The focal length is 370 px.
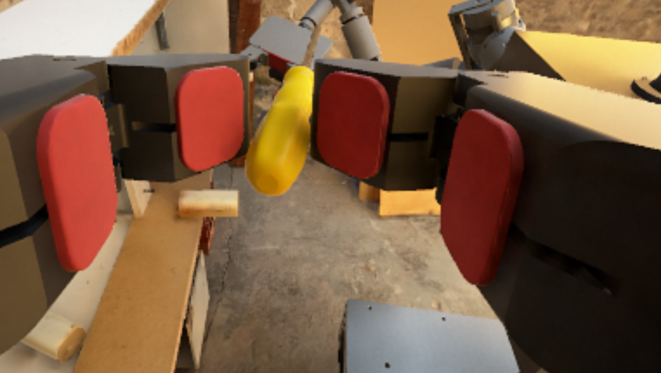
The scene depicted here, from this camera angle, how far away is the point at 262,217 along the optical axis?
180.0 cm

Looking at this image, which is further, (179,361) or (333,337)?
(333,337)

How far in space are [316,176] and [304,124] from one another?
6.351ft

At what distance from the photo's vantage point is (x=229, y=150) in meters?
0.14

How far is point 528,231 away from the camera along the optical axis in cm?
6.7

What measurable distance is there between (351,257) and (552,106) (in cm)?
167.8

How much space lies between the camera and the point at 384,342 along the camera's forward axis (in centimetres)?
100.2

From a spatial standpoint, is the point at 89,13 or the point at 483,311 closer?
the point at 89,13

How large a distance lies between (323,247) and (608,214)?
170.1cm

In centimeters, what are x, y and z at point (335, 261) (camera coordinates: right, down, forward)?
(0.8, 31.5, 169.3)

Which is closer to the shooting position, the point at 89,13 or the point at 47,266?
the point at 47,266

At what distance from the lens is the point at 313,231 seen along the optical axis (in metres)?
1.79

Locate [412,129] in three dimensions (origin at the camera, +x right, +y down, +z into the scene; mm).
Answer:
(25, -19, 119)

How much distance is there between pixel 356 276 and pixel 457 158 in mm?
1609

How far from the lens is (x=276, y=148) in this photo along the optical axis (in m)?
0.13

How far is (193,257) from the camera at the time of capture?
0.70 m

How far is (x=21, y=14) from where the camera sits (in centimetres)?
32.7
